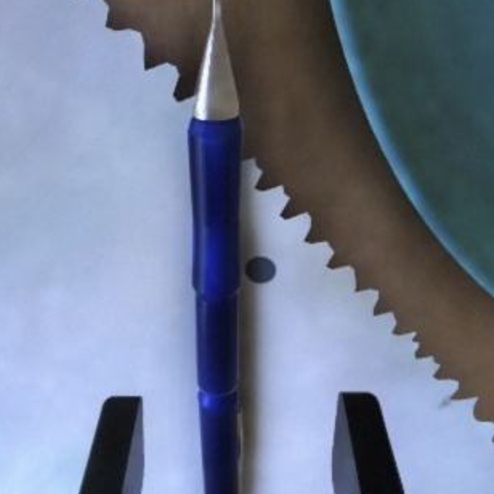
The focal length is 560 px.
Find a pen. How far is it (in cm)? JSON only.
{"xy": [220, 413], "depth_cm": 13.4}
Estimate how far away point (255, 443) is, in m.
0.147
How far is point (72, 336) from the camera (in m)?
0.133
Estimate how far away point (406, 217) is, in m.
0.140
